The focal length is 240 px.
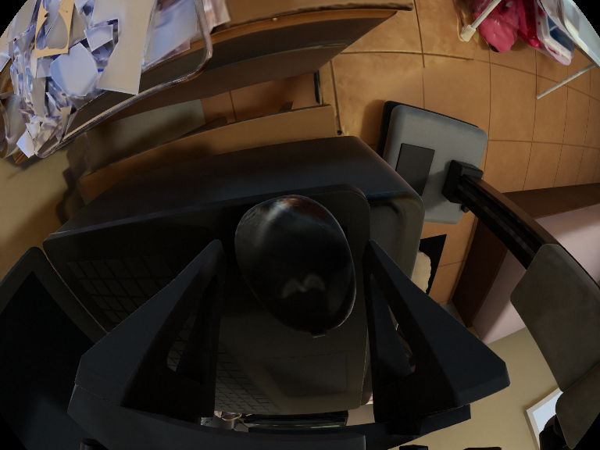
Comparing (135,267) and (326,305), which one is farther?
(135,267)

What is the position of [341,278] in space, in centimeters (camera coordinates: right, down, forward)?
(1.7, 2.2, 9.8)

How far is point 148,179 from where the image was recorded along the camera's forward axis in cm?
23.7

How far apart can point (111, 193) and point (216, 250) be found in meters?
0.23

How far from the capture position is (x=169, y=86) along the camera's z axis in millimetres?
105

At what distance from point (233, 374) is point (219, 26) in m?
0.29

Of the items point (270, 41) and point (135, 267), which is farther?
point (270, 41)

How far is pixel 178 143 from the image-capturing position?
25.9cm

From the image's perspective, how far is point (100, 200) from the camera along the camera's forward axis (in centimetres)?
21.5

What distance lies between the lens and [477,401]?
3.064 ft

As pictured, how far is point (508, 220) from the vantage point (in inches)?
21.11

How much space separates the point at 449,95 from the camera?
0.86 m

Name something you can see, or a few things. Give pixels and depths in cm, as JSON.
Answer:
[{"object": "black mouse", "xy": [316, 283], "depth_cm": 9.2}, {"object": "paper scrap", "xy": [130, 51], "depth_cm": 7.3}]

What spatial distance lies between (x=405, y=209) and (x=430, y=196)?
0.93 meters

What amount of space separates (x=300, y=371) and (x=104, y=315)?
7.55 inches

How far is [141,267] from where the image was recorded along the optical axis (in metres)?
0.13

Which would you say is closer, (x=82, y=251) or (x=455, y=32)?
(x=82, y=251)

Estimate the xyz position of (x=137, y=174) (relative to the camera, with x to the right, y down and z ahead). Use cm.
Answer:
(-21.9, -6.8, 27.5)
